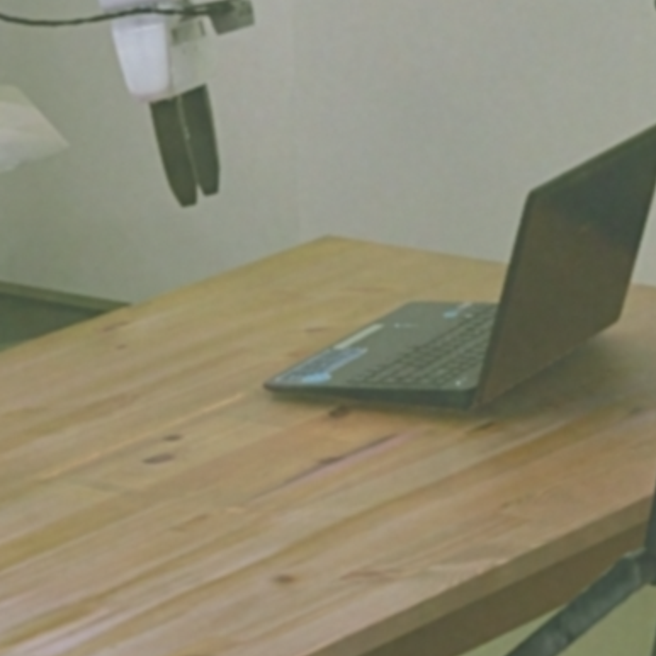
Measured in 3D, the distance from point <288, 279> to point <447, 344> is 1.2 ft.
Measured in 3D, the distance from point <508, 495> to the black laptop near <427, 362> is 1.0 ft.
Measured in 3D, the distance from point <576, 223> to point <41, 592> is 2.2 ft.
Measured in 3D, the distance from point <515, 468> to point <124, 524> is 1.1 ft.
The range from the camera to the black laptop near <427, 362> is 13.5 ft.
Judging by eye, point <447, 344> is 13.7 ft from the camera.
Along the camera's viewing axis, point <515, 468> is 12.8 ft out.
